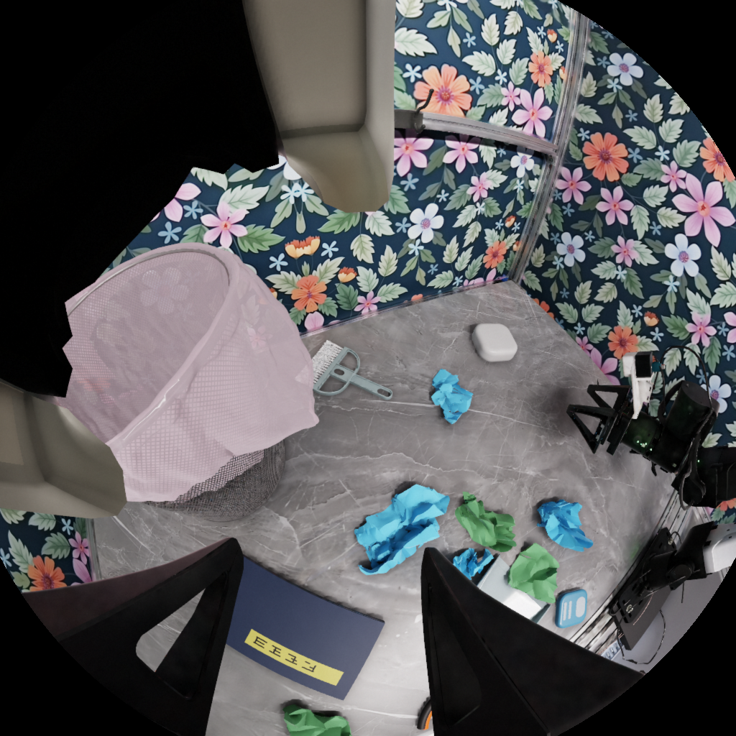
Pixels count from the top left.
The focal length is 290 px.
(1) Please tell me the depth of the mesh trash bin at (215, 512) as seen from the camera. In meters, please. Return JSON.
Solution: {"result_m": 0.27}
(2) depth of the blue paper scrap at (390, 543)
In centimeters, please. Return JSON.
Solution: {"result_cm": 32}
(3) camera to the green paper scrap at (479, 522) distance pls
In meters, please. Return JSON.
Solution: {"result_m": 0.34}
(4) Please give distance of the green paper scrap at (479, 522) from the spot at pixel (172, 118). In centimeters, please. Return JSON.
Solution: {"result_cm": 44}
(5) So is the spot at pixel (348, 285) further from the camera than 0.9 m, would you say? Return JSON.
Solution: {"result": false}
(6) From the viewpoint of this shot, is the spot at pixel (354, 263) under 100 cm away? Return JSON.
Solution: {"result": true}
